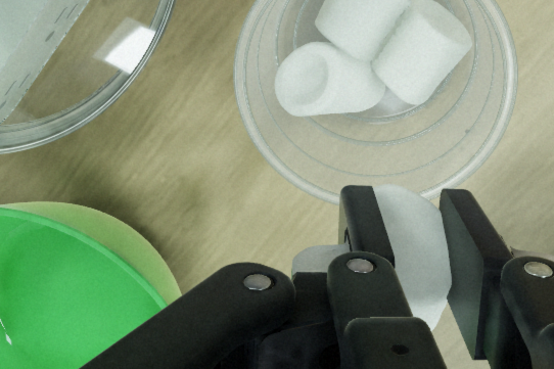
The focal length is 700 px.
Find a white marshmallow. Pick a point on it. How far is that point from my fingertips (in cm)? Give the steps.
Where the fingertips would meet: pixel (402, 223), depth ≈ 16.7 cm
White marshmallow: pixel (320, 87), depth ≈ 25.9 cm
Forward = object depth - fingertip depth = 25.9 - 16.7 = 9.2 cm
Right of the fingertips ≈ -1.5 cm
Down from the fingertips ≈ -3.3 cm
Distance = sqrt(forward^2 + right^2 + down^2) = sqrt(9.2^2 + (-1.5)^2 + (-3.3)^2) = 9.9 cm
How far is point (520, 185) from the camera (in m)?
0.29
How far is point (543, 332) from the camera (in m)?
0.10
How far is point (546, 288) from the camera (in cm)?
11.5
